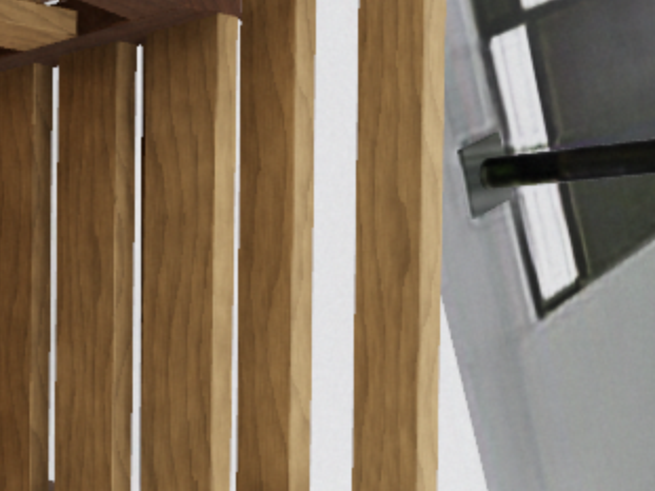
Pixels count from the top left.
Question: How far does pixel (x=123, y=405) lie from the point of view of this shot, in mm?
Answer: 250 millimetres

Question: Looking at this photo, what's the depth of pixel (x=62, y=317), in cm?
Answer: 26.3 centimetres

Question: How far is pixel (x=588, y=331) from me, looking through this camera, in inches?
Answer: 80.7 inches

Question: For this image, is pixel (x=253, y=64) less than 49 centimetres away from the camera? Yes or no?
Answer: yes

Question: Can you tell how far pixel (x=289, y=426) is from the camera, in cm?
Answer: 24.0 centimetres

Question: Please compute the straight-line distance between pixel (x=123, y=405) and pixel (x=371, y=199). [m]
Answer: 0.068 metres

